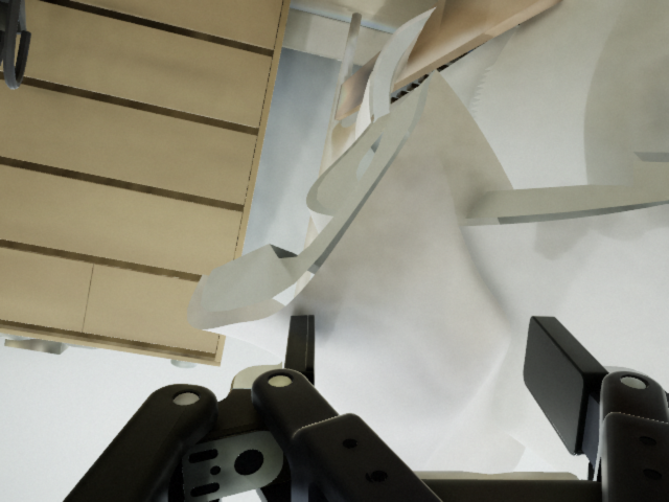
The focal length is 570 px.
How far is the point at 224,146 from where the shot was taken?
5.581ft

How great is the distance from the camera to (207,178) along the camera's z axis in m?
1.705

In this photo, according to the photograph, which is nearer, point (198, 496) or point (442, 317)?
point (198, 496)

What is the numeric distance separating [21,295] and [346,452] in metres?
1.834

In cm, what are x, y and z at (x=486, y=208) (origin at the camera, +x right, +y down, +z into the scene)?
(5.8, -1.6, 21.7)

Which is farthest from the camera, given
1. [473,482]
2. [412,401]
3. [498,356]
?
[498,356]

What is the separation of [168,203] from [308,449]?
168.8cm

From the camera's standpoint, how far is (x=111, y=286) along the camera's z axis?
1.704 metres

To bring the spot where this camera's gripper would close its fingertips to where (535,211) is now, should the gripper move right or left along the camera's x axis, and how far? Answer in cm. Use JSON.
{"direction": "right", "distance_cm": 4.4}

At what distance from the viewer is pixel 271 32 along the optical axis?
1.681 meters

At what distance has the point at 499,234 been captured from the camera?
198 millimetres

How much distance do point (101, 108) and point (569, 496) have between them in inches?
69.45

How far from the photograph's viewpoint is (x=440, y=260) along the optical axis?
195mm

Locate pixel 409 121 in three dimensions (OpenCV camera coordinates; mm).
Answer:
(32, -55, 244)

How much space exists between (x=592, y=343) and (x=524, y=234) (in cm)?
5.4

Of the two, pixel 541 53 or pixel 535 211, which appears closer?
pixel 535 211

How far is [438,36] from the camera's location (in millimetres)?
1060

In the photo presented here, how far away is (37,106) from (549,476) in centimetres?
181.5

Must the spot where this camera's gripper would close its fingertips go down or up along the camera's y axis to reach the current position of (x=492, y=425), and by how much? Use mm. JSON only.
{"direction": "down", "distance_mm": 80}

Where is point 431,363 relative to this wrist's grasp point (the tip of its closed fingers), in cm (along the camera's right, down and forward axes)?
(0.7, 1.2, 1.9)

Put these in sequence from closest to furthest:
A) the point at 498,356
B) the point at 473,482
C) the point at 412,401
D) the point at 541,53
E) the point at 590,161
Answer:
the point at 473,482, the point at 412,401, the point at 498,356, the point at 590,161, the point at 541,53

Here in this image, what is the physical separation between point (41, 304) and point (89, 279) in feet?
0.514

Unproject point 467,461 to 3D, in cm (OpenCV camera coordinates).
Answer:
(8.4, 13.3, 36.0)

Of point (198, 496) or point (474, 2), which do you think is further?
point (474, 2)

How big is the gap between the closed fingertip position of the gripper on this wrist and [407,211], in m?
0.042

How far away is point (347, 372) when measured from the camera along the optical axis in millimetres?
185

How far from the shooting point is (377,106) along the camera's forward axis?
90.4cm
